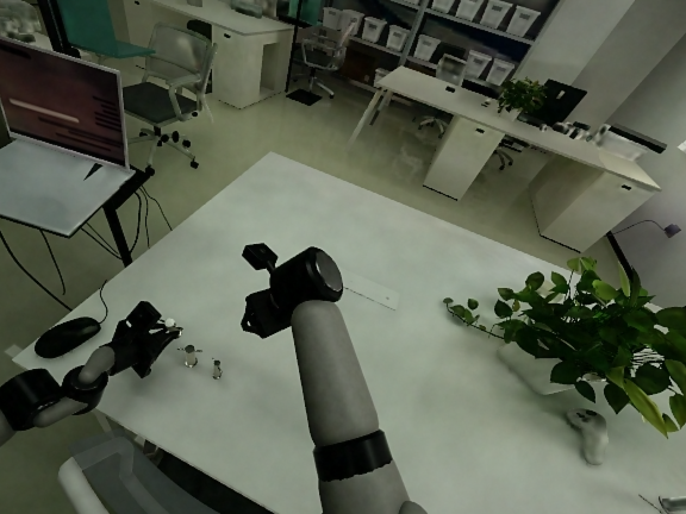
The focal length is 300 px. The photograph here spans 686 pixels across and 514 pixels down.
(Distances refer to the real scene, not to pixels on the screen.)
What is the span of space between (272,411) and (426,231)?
3.086 feet

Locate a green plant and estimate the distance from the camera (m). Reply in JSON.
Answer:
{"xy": [609, 339], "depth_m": 0.785}

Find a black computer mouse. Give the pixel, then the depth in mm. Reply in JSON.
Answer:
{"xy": [86, 326], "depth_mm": 591}

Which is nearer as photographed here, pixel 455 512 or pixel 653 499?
pixel 455 512

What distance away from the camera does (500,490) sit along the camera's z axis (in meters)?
0.68

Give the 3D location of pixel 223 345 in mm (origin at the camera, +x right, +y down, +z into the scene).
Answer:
(-293, 216, 696)

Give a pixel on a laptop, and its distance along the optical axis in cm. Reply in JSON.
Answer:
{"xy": [36, 181], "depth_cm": 64.7}

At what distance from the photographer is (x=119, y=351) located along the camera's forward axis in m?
0.48

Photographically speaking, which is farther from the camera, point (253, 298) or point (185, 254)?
point (185, 254)

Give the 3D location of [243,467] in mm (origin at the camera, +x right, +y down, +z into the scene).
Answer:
(-192, 399, 551)

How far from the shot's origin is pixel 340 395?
0.825 feet

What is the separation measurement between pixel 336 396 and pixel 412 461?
54.2 centimetres

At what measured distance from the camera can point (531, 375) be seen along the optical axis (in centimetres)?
88.8

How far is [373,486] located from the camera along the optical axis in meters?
0.22

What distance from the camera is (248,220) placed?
1.03 meters

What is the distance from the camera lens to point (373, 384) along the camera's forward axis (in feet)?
2.48

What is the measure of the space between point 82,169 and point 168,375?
22.91 inches

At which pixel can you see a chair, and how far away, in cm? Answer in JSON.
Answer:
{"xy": [173, 85], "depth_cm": 179.3}

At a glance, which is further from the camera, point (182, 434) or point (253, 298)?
point (182, 434)

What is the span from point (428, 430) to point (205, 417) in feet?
1.63

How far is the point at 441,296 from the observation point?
1.05m
